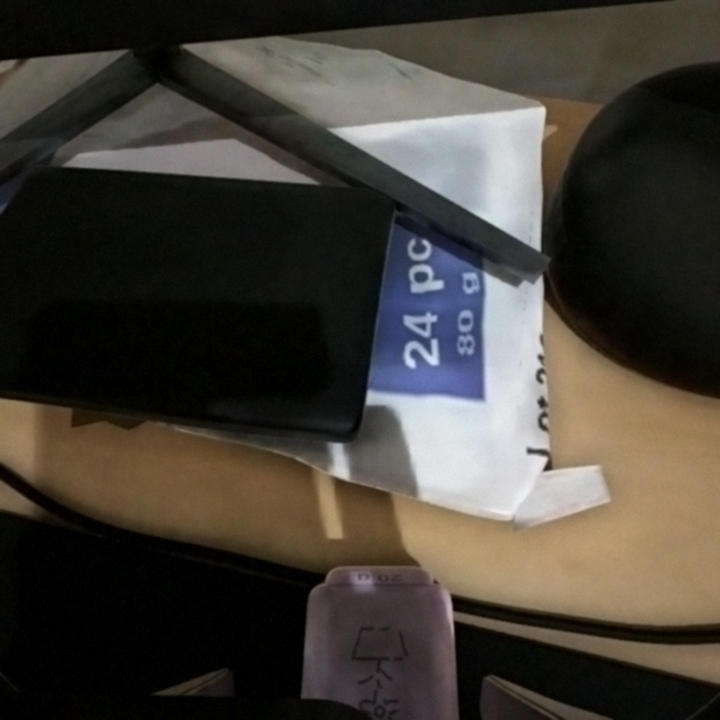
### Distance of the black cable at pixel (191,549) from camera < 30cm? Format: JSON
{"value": true}

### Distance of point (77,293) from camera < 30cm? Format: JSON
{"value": true}

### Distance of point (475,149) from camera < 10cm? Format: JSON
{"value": false}

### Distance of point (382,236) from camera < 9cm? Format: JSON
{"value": false}

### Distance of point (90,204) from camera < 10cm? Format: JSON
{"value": false}

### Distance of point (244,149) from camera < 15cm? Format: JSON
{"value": false}

